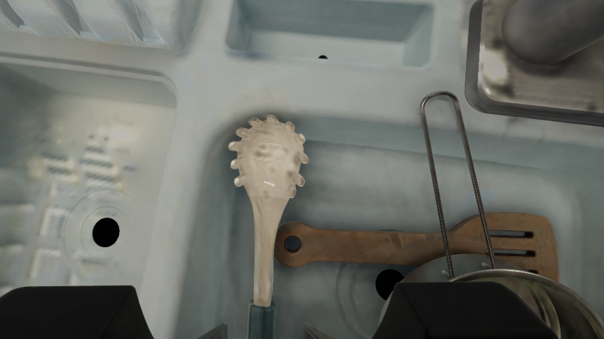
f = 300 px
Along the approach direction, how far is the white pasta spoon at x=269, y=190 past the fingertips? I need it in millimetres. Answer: About 36 mm along the axis.
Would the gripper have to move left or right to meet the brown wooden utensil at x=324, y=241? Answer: That's right.
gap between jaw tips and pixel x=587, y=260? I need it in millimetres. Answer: Estimated at 177 mm.
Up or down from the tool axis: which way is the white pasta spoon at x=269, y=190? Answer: Move up.
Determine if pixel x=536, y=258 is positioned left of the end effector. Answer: no
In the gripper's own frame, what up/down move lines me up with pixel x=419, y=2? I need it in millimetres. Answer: In the tool frame, the vertical correction needed to align with pixel x=419, y=2 is 147 mm up.
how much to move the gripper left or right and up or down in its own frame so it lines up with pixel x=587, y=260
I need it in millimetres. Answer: Move the gripper 175 mm right and 18 mm up.
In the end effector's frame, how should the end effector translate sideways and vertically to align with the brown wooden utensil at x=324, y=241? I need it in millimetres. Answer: It's 35 mm right and 19 mm up.
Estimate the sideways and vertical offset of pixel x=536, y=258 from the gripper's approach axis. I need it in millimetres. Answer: To center pixel x=536, y=258 on the tool axis, the gripper moves 149 mm right and 17 mm up.
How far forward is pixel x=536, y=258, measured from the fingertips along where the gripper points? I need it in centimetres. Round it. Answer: About 2 cm, forward only.
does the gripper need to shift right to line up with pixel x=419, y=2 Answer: yes
